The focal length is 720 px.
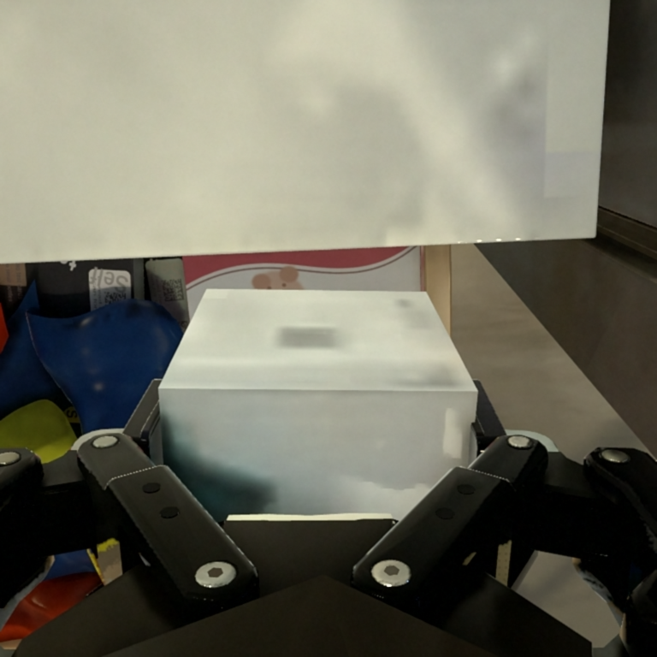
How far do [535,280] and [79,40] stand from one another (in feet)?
1.05

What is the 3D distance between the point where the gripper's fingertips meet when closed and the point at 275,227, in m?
0.10

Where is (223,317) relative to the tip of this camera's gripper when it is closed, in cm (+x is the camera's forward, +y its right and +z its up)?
(0.3, -2.8, 2.4)

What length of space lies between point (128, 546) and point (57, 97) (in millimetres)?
199

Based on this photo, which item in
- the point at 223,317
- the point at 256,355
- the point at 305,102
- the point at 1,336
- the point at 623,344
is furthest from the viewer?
the point at 1,336

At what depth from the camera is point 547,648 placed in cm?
9.9

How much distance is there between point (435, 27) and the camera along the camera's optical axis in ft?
0.85

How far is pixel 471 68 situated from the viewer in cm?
26.1

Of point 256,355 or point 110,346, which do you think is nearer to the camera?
point 256,355

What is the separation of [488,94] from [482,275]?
3.232 feet

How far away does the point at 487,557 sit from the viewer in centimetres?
13.0

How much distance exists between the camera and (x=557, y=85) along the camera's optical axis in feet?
0.86

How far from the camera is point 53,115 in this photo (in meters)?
0.27

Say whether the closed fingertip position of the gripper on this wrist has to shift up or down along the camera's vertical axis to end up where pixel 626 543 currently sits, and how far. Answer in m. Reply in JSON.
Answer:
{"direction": "down", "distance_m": 0.023}

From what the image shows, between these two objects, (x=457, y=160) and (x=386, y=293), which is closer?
(x=386, y=293)

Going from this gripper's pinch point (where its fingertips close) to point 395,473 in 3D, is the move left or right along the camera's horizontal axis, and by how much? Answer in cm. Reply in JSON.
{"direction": "right", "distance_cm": 1.9}

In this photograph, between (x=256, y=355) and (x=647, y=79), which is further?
(x=647, y=79)

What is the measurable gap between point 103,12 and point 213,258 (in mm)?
165

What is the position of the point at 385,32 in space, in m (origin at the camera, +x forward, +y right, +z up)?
(0.259, 0.021, 0.107)

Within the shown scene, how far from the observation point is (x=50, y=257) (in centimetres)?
28.7

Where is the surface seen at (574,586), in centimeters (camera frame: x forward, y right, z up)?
(140.0, 48.1, -50.4)

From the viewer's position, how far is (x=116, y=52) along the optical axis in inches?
10.39

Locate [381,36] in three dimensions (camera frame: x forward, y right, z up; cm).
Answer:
(25.9, 1.9, 10.6)

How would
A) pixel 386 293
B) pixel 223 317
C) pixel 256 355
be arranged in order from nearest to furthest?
pixel 256 355, pixel 223 317, pixel 386 293

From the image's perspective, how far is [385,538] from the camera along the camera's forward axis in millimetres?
113

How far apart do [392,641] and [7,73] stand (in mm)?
266

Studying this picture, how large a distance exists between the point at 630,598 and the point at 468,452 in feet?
0.22
